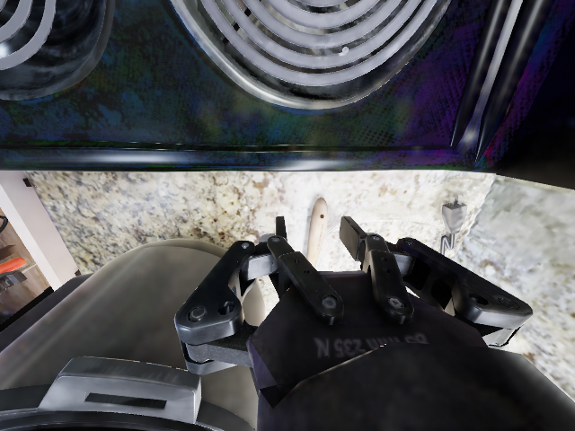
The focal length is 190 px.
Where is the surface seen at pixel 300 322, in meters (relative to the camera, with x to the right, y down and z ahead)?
(0.005, 0.039, 0.070)

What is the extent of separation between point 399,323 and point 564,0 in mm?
268

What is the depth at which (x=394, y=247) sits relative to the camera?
0.12 meters

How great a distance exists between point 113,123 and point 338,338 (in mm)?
227

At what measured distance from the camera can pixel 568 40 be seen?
0.488 feet

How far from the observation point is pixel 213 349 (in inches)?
2.73

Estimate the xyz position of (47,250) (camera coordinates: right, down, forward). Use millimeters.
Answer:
(-395, 58, 315)

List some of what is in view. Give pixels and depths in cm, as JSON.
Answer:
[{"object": "wooden spatula", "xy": [319, 233], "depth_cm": 26.1}]

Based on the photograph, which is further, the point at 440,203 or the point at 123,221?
the point at 440,203

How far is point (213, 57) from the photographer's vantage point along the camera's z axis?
14.9cm

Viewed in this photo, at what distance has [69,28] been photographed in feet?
0.51

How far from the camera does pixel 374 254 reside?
101mm

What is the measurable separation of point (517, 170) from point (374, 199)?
0.13 metres

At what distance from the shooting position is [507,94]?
0.539ft

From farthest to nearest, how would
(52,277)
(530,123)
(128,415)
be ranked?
(52,277) → (530,123) → (128,415)

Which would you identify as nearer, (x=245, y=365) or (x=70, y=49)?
(x=245, y=365)

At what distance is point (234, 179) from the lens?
245 mm

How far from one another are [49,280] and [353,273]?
50.7cm
